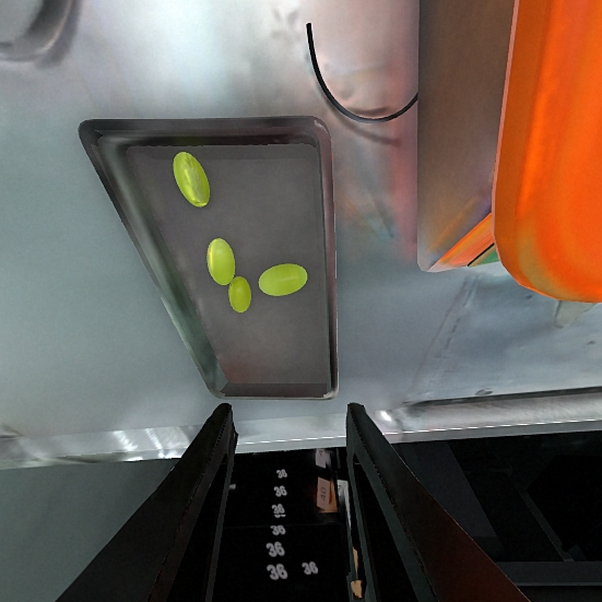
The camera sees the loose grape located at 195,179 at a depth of 5.3in.
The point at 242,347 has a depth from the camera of 8.4in.
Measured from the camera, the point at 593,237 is 2.0in away.
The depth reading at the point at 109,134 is 4.5in.
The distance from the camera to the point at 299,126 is 4.5in.
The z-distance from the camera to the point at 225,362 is 8.5in.
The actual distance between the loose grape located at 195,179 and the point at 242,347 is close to 5.2in.
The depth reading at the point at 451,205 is 4.6in.
